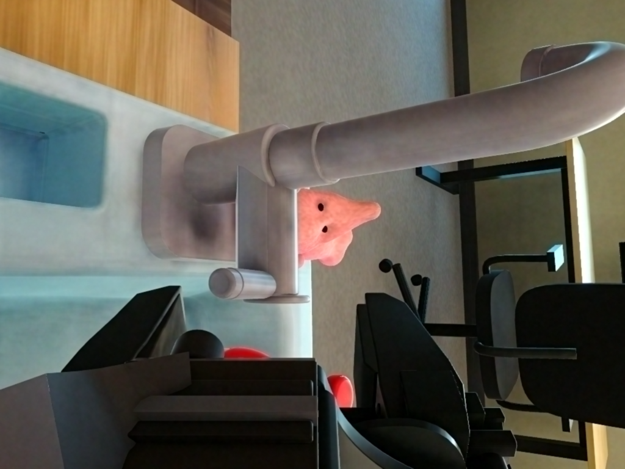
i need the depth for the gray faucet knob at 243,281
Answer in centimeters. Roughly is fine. 15 centimeters
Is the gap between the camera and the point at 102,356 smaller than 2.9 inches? Nope
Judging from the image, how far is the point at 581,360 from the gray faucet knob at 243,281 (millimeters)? 1812 millimeters
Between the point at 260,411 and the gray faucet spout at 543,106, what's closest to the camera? The point at 260,411
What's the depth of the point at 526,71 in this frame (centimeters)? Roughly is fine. 19 centimeters
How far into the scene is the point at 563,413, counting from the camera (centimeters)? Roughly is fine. 173 centimeters
